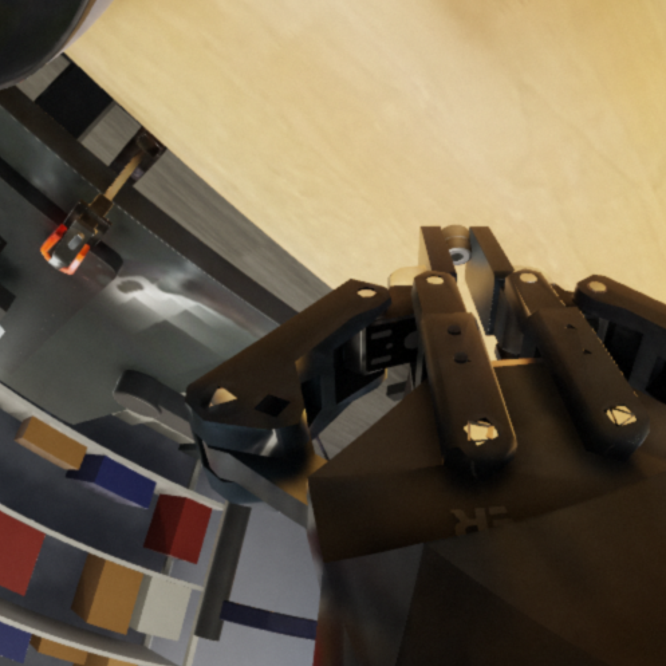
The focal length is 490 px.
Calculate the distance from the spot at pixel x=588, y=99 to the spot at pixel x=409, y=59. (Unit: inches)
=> 3.7
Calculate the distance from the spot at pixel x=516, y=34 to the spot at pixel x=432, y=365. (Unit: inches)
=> 6.8
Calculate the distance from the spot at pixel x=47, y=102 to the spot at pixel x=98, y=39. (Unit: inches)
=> 16.5
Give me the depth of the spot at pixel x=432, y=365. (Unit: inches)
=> 3.6
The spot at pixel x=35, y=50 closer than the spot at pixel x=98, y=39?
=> Yes.
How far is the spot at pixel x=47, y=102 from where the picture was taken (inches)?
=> 20.5
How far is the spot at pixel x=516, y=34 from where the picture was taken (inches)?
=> 6.9
